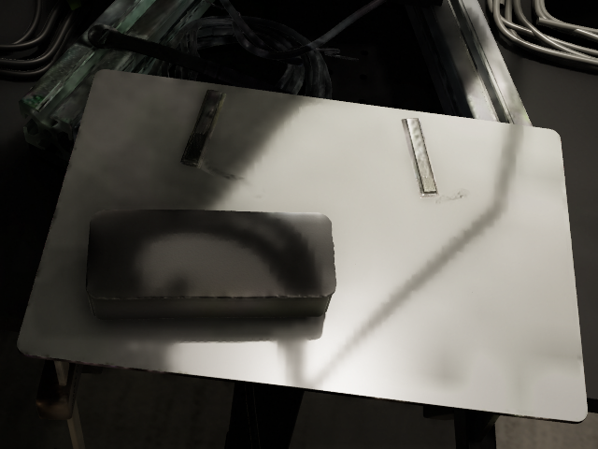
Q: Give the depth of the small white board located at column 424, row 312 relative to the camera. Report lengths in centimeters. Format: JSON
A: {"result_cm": 49.9}
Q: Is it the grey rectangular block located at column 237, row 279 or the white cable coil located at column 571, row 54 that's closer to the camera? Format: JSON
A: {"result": "grey rectangular block"}
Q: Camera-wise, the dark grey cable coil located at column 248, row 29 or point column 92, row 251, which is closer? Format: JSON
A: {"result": "point column 92, row 251"}
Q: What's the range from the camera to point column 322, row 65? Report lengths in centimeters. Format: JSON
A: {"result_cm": 64.1}
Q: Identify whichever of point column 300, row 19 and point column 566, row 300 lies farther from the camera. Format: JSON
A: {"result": "point column 300, row 19"}
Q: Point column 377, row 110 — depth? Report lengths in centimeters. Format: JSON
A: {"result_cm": 57.8}
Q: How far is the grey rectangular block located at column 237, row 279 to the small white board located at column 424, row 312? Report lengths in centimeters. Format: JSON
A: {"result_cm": 10.9}
